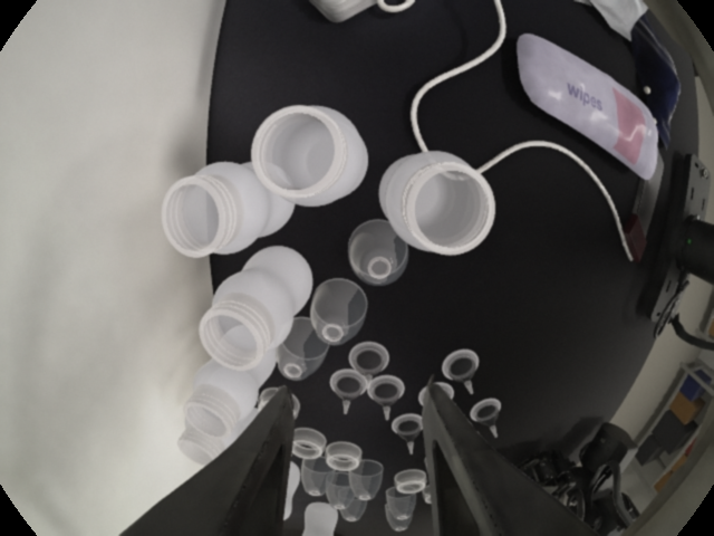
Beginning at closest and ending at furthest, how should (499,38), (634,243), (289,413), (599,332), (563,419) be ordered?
(289,413)
(499,38)
(634,243)
(599,332)
(563,419)

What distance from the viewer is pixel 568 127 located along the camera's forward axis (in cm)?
17.3

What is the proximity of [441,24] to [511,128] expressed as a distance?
98 millimetres

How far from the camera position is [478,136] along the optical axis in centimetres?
18.4

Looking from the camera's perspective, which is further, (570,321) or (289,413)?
(570,321)

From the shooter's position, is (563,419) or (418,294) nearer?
(418,294)

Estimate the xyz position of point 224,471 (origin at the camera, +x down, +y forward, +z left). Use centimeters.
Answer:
(4.6, 4.8, 3.0)

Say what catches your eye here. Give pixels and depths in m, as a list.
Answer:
- ring [414,485]: 0.314 m
- white power cable [450,73]: 0.154 m
- bottle [245,306]: 0.134 m
- clear dome cap [383,266]: 0.173 m

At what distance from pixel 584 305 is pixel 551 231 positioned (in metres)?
0.09

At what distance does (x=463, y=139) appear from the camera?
0.610ft

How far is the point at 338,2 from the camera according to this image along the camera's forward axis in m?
0.13

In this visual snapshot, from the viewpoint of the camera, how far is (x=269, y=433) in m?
0.07

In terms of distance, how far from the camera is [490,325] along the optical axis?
0.23 m

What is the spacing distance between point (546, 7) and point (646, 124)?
132 millimetres

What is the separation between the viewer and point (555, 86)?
143 millimetres

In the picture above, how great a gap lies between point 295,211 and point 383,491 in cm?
39.7

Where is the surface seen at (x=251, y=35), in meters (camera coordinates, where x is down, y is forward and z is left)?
(-0.184, 0.164, 0.083)

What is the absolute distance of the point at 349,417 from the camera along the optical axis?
27.5cm
